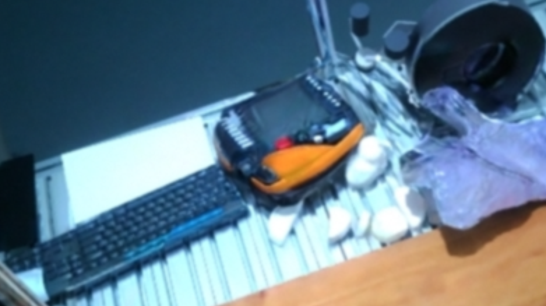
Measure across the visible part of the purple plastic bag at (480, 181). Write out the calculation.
Physical size ≈ 17.1 cm
Edge pixels: (468, 227), (497, 118)
Size in the image = sqrt((497 - 468)^2 + (227 - 118)^2) = 113 px
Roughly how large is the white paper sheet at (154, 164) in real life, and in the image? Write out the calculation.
Physical size ≈ 27.8 cm
Edge pixels: (68, 189), (210, 149)
Size in the image = sqrt((210 - 68)^2 + (189 - 149)^2) = 148 px
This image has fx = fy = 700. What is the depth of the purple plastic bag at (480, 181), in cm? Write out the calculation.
Depth = focal length * physical size / size in the image = 700 * 17.1 / 113 = 105.9 cm
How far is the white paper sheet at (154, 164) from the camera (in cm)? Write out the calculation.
Depth = focal length * physical size / size in the image = 700 * 27.8 / 148 = 131.5 cm
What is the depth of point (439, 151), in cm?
108.8
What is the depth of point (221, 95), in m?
2.459
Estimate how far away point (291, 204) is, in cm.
118.8
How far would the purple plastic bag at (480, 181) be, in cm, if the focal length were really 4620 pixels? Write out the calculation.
Depth = focal length * physical size / size in the image = 4620 * 17.1 / 113 = 699.1 cm
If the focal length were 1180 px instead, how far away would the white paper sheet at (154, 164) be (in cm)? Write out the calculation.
Depth = focal length * physical size / size in the image = 1180 * 27.8 / 148 = 221.6 cm
